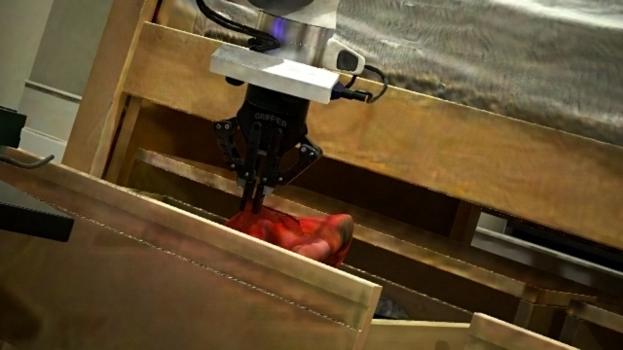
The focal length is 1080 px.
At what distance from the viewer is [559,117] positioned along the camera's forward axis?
1236mm

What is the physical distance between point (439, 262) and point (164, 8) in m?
0.579

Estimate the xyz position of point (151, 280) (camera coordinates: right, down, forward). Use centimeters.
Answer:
(-16.2, 10.7, 109.3)

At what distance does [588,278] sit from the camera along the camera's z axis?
2.858 meters

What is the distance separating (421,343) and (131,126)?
682 mm

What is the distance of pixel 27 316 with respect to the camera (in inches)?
46.03

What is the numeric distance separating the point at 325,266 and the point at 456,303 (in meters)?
0.906

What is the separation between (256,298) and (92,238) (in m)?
0.215

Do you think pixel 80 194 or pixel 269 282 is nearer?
pixel 269 282

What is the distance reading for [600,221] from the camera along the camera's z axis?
1.198m

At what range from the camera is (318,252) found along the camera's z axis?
1.136 meters

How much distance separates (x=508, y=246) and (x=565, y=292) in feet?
5.294

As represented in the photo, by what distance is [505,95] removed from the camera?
1274mm

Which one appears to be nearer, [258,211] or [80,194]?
[80,194]

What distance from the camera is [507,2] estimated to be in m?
1.270

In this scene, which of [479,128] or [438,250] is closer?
[479,128]

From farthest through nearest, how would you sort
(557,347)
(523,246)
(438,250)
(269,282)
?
(523,246) > (438,250) > (269,282) > (557,347)

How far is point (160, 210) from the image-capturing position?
1.100 metres

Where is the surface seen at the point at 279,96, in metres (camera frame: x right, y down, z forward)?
(-0.035, -0.087, 1.197)

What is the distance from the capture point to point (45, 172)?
118.5 centimetres

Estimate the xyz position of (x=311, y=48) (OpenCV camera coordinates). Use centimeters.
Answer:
(0.1, -13.9, 118.7)

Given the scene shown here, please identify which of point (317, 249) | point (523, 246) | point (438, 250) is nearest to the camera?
point (317, 249)

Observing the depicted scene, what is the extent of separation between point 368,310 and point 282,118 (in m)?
0.324
